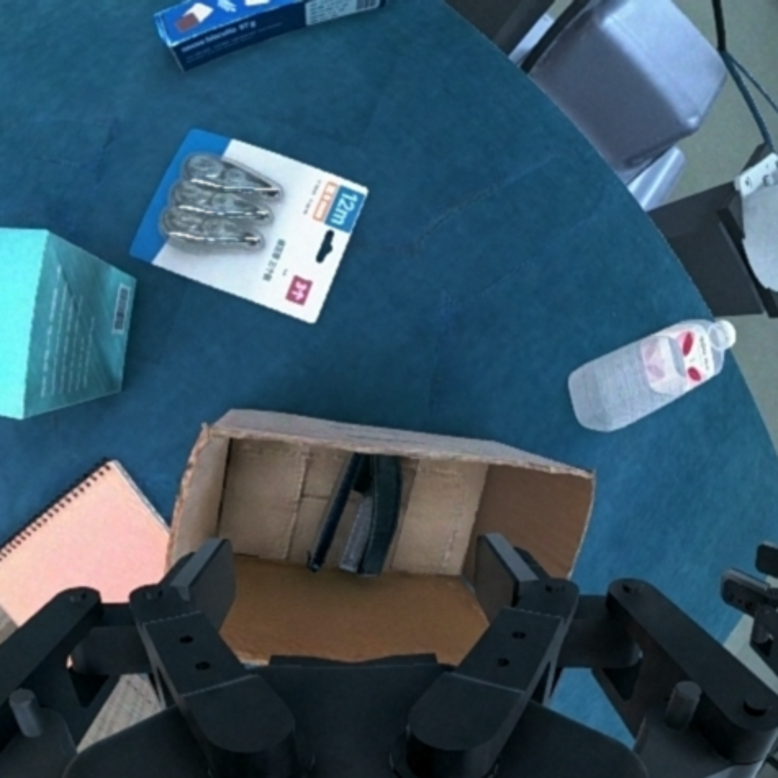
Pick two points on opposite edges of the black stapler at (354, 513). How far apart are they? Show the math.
Physical size ≈ 5.7 cm
Opposite edges: (326, 503), (396, 528)
Size in the image = sqrt((396 - 326)^2 + (528 - 503)^2) = 74 px
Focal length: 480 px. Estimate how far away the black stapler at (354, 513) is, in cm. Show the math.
Distance = focal length * physical size / size in the image = 480 * 5.7 / 74 = 37.0 cm
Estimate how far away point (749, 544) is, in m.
0.479
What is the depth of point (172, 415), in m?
0.359
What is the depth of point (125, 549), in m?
0.350
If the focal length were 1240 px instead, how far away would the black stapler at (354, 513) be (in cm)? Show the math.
Distance = focal length * physical size / size in the image = 1240 * 5.7 / 74 = 95.5 cm
